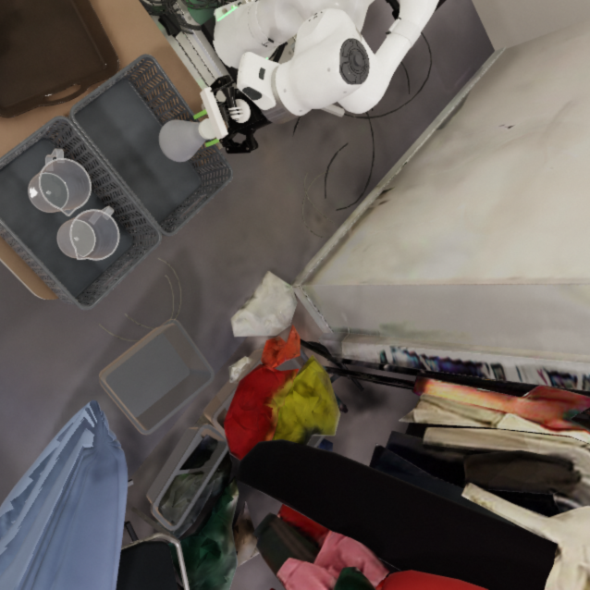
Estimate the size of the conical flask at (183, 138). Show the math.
Real size ≈ 8.4 cm
Edge pixels: (183, 120), (183, 161)
Size in the image = 161 - 120 = 41 px
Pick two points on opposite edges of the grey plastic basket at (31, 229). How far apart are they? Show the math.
Real size ≈ 30.6 cm
Edge pixels: (10, 149), (119, 283)
Size in the image = √((119 - 10)² + (283 - 149)²) = 173 px
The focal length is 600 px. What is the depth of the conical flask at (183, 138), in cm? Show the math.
Distance = focal length × real size / size in the image = 600 × 8.4 / 41 = 122.9 cm
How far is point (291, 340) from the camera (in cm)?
238.8
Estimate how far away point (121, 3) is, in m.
1.30
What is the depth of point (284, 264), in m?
2.65
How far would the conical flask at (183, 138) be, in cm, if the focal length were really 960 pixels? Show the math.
Distance = focal length × real size / size in the image = 960 × 8.4 / 41 = 196.7 cm
